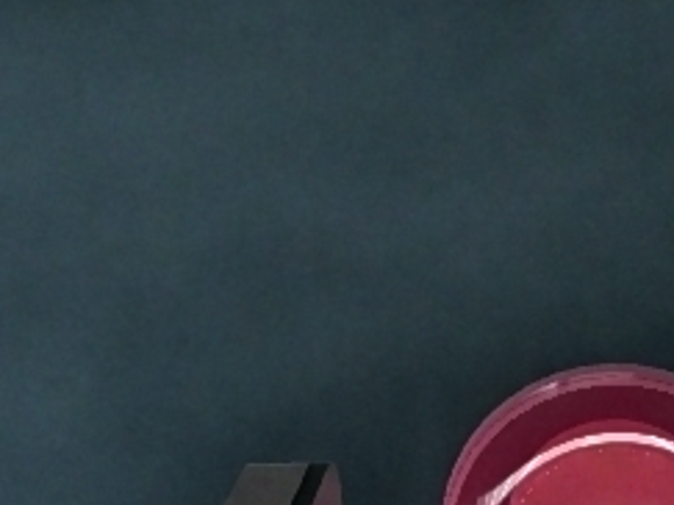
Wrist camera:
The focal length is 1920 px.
Calculate the distance from the pink whiteboard magnet @ [603, 461] to point [45, 323].
A. 26 millimeters
B. 50 millimeters
Answer: B
How far does point [131, 51] lie from the point of view of this shot?
A. 331 millimeters
B. 164 millimeters
Answer: B
does the pink whiteboard magnet @ [603, 461] sit further than 100 millimeters away from the lens
A. Yes
B. No
Answer: A
Range to point [386, 473]?
A. 170 millimeters
B. 520 millimeters
C. 297 millimeters
D. 97 millimeters
Answer: A
